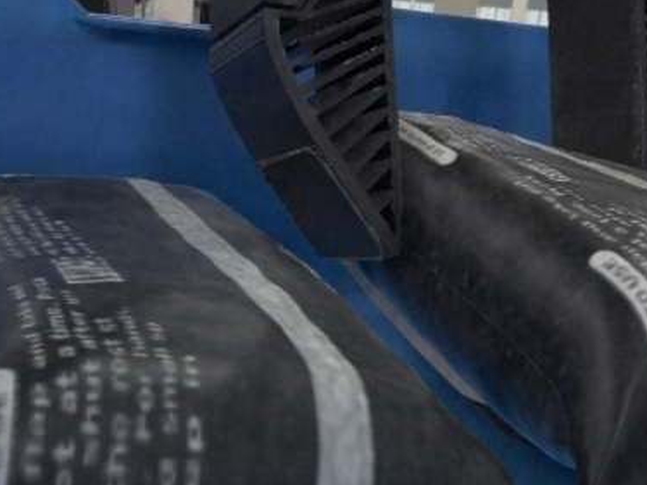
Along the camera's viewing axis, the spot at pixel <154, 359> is 7.7 cm out.
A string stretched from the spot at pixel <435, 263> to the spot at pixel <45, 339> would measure 6.5 cm.
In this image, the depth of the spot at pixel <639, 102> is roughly 16.1 cm.
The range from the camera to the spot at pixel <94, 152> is 17.5 cm.
